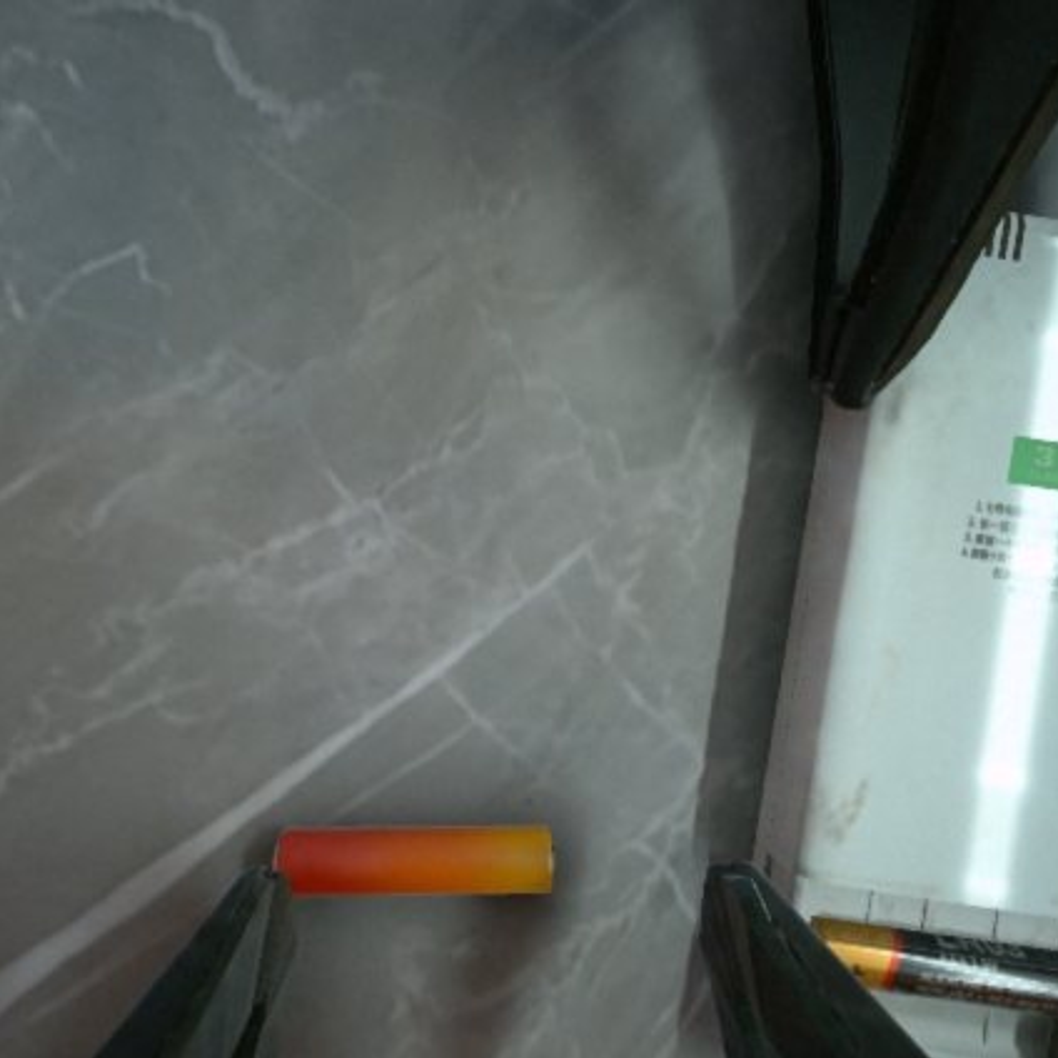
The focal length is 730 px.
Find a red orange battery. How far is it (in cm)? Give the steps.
Pixel: (495, 857)
Edges: (275, 860), (555, 860)
Span in pixels = 555 - 275 = 280 px
Real span ≈ 4.2 cm
Distance = focal length × real span / span in pixels = 730 × 4.2 / 280 = 10.9 cm
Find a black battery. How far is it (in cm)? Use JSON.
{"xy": [959, 961], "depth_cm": 10.9}
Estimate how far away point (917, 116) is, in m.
0.086
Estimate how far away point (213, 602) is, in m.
0.119
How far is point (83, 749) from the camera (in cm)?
11.8
